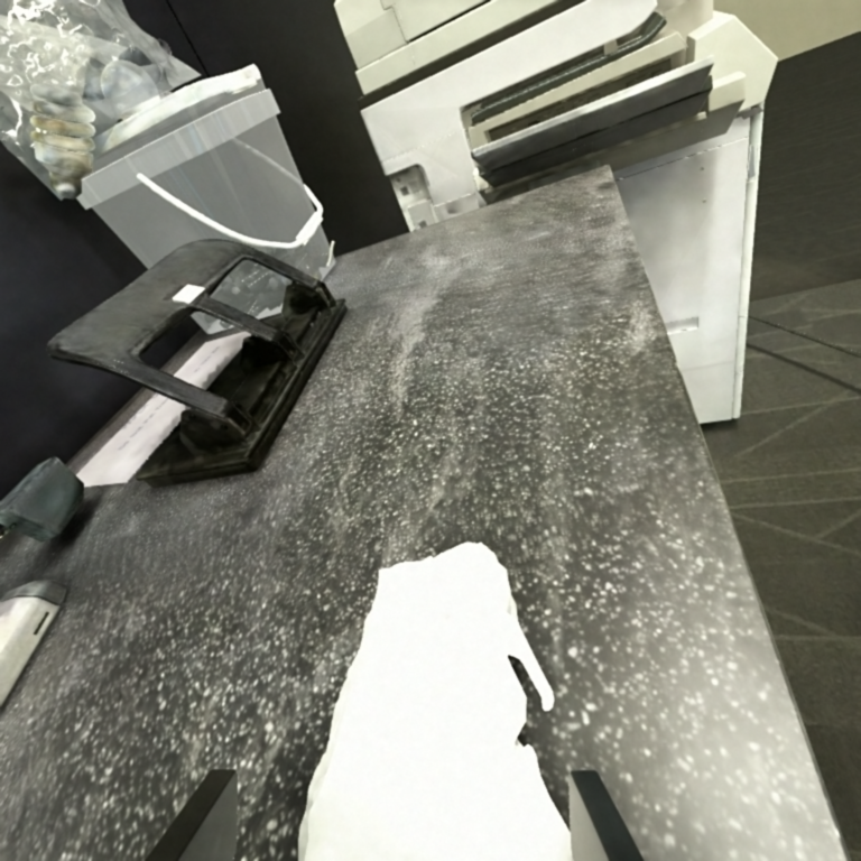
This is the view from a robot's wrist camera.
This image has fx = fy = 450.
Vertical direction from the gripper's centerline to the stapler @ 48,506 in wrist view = up
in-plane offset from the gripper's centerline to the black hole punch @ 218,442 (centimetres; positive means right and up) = [-16.5, 10.1]
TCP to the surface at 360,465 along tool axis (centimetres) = 18.7
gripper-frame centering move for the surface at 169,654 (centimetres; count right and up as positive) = [-14.2, -2.3]
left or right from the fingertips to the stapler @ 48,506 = left
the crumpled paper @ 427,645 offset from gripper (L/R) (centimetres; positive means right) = 0.6
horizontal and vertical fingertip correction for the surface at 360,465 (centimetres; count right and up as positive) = [-4.3, 8.3]
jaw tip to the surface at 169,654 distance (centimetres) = 19.5
